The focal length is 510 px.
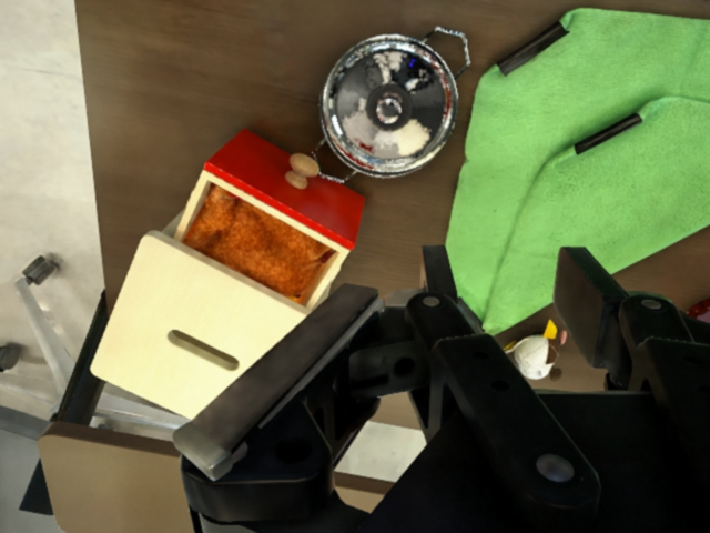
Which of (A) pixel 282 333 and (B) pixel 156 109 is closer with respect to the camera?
(A) pixel 282 333

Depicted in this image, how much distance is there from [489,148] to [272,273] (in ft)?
0.66

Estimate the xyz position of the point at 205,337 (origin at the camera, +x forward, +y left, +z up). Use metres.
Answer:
(0.389, 0.114, -0.054)

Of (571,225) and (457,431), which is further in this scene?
(571,225)

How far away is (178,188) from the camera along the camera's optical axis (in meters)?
0.45

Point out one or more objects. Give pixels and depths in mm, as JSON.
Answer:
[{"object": "wooden box", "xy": [183, 343], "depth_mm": 402}, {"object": "steel pot lid", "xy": [386, 121], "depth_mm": 365}]

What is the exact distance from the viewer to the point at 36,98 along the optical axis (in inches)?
45.69

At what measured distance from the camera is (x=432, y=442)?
0.08 metres

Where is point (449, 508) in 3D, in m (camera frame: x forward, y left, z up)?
(0.072, -0.013, -0.034)

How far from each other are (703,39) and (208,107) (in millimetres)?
370

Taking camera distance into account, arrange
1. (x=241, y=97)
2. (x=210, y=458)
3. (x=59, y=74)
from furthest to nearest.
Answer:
(x=59, y=74) > (x=241, y=97) > (x=210, y=458)

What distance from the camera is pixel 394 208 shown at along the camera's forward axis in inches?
17.42

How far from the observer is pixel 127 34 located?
0.39 meters

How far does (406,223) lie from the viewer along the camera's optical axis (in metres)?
0.45

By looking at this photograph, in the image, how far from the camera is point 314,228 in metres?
0.35

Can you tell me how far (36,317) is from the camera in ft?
4.28

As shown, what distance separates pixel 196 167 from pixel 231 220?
0.317ft

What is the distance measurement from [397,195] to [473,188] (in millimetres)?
63
